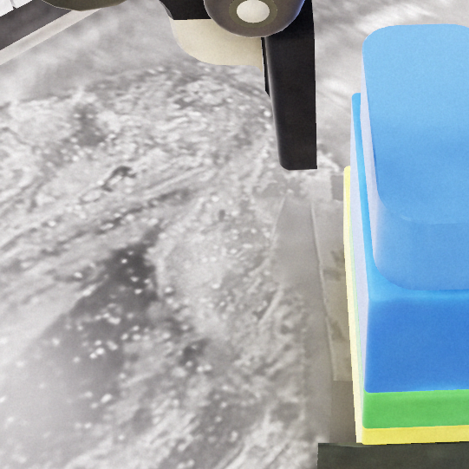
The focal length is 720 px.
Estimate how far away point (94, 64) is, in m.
0.35
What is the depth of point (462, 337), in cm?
15.0
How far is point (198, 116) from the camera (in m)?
0.32
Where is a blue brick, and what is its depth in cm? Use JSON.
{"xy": [415, 240], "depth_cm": 12.9}
